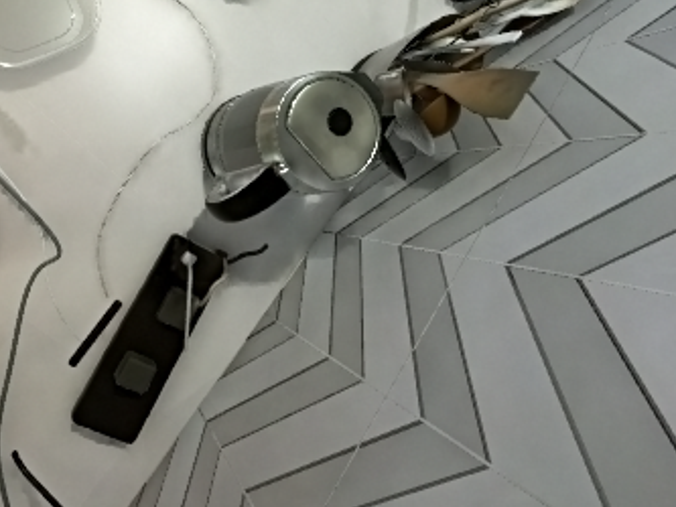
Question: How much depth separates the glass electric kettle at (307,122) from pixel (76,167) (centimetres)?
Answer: The depth of pixel (76,167) exceeds that of the glass electric kettle at (307,122) by 9.6 cm.

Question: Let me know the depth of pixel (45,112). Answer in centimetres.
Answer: Pixel (45,112) has a depth from the camera of 51.2 cm.

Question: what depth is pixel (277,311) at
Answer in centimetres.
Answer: Pixel (277,311) is at a depth of 68.6 cm.

